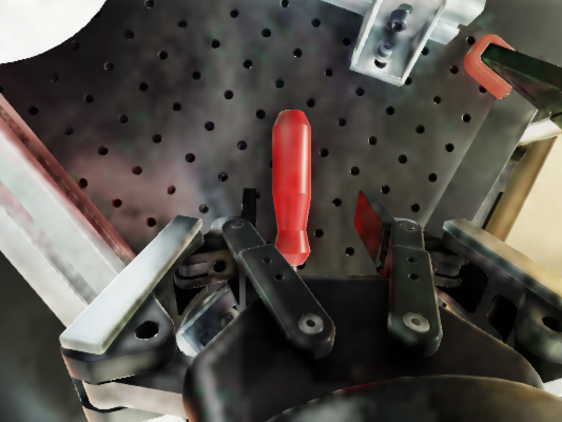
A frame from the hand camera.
A straight line from the screwdriver at x=299, y=172 to point x=471, y=303 would be 11.2 centimetres long.
A string stretched from point x=255, y=366 to point x=2, y=92 would measure 24.8 centimetres.
The camera sees the screwdriver at x=299, y=172 at a depth of 19.5 centimetres.
The distance separating point x=18, y=282 and point x=559, y=19 is roughly 44.6 centimetres.
The camera sees point x=471, y=303 at a depth of 12.2 centimetres.
Between point x=150, y=184 and point x=82, y=358, the distance is 15.9 centimetres.
Of point x=82, y=358 and point x=18, y=282, the camera is closer to point x=82, y=358.
The range from the camera to point x=2, y=92 is 20.6 centimetres.
